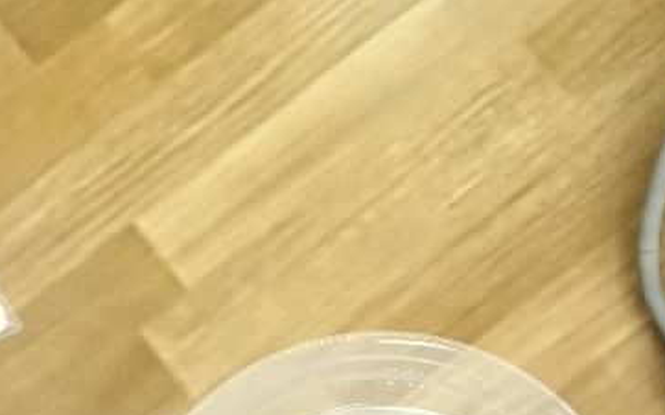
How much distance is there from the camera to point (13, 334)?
0.294 metres

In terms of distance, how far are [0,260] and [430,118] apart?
0.136 metres

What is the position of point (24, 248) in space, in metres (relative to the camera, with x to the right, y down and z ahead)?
(-0.093, 0.012, 0.295)

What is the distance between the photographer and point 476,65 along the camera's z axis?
29.5 centimetres

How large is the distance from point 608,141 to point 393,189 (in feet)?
0.217

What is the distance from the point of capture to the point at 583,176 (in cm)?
29.3

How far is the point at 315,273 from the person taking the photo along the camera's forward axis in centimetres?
29.3

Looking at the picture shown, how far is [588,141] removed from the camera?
29.4 centimetres

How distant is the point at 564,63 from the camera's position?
11.60 inches

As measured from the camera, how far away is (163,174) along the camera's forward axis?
295 millimetres

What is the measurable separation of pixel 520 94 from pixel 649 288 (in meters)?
0.068

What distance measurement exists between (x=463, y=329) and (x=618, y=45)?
0.097 m

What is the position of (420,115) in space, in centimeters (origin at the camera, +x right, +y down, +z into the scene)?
(2.7, -2.7, 29.5)

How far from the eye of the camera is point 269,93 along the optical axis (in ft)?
0.969

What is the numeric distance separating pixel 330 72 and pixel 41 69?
8.7 cm

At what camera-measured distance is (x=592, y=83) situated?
0.966ft

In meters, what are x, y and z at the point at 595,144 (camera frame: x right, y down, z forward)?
(0.079, -0.019, 0.294)
